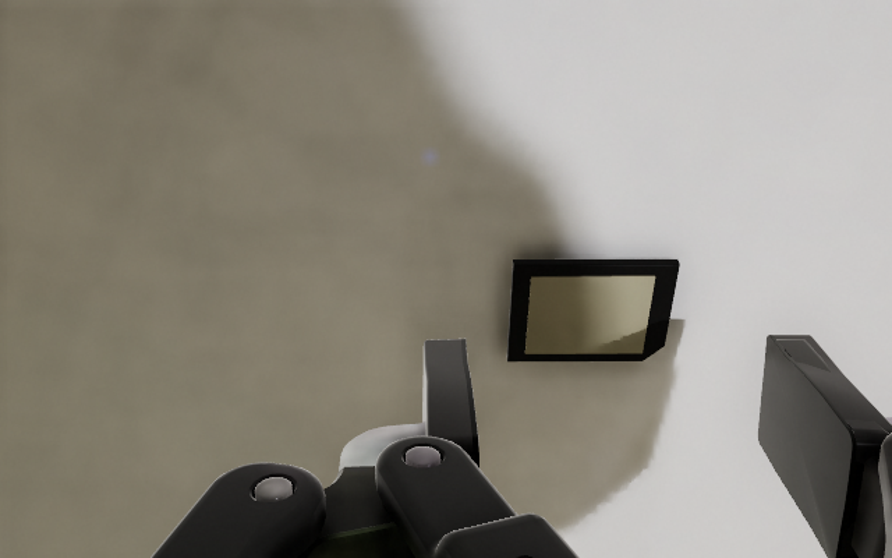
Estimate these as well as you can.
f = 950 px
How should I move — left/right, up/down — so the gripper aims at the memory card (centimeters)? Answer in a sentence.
Lining the jaws up with the memory card requires a translation of 0.3cm left and 0.1cm up.

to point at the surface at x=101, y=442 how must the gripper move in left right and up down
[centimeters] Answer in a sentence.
The lateral and vertical move bringing the gripper in line with the surface at x=101, y=442 is 10.5cm left and 3.0cm down.

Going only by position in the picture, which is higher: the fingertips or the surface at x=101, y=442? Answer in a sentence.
In the picture, the fingertips appear higher than the surface at x=101, y=442.

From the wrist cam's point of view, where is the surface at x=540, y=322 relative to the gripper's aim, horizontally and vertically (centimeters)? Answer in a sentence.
For the TCP to aim directly at the surface at x=540, y=322, the required in-plane correction is 1.1cm left and 0.2cm up.

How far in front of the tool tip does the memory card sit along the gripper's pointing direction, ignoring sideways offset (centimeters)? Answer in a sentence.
In the gripper's forward direction, the gap from the tips to the memory card measures 2.2cm.

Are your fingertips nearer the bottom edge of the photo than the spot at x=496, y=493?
No.

